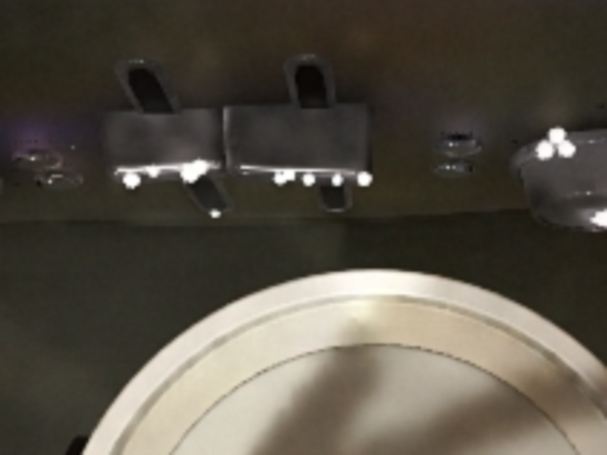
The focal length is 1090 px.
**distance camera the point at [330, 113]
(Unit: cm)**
about 24.0 centimetres

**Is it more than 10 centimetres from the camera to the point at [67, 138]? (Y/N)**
Y

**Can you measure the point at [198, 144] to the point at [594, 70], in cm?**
about 8.6 centimetres

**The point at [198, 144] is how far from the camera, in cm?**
about 24.4 centimetres

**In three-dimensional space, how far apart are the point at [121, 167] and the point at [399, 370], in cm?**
about 12.8 centimetres

